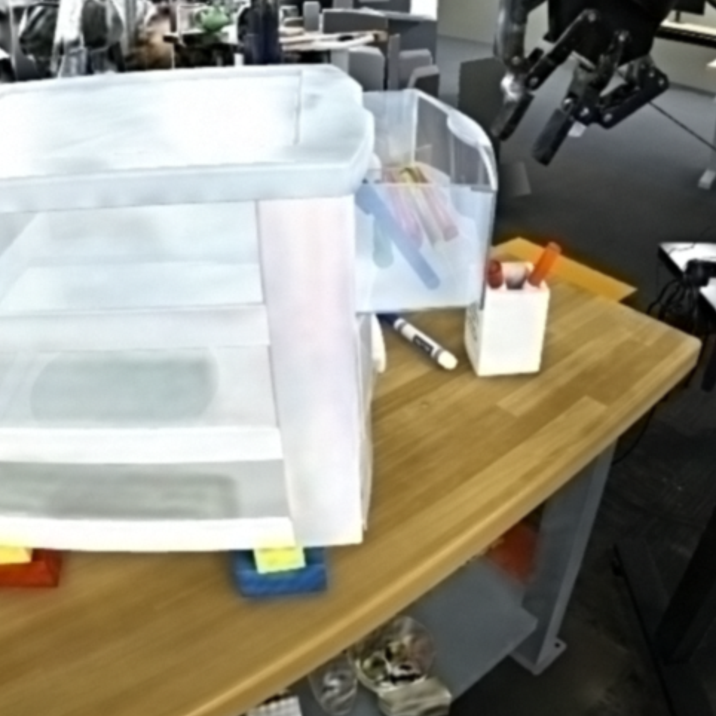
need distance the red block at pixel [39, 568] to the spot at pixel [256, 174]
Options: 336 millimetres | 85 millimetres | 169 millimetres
336 millimetres
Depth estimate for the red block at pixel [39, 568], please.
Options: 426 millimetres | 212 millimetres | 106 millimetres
426 millimetres
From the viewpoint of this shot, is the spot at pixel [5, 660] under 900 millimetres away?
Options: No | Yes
Yes
